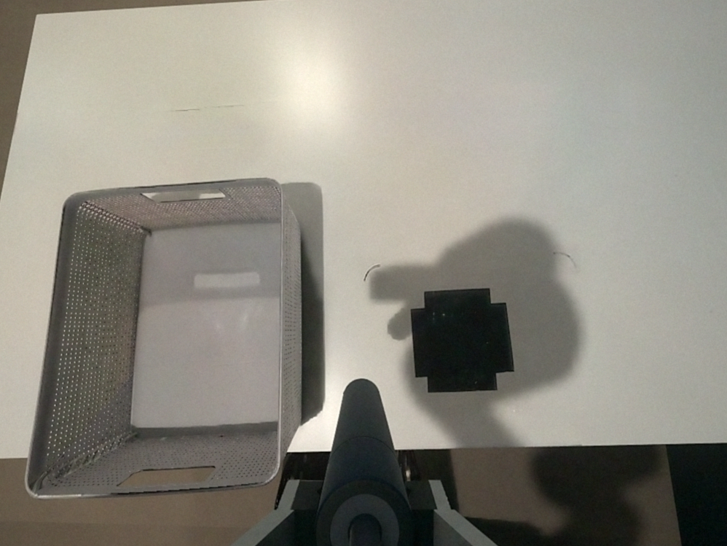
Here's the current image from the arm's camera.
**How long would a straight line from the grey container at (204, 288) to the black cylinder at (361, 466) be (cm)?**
45 cm

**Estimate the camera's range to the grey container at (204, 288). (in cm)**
48 cm

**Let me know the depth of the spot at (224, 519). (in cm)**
110 cm

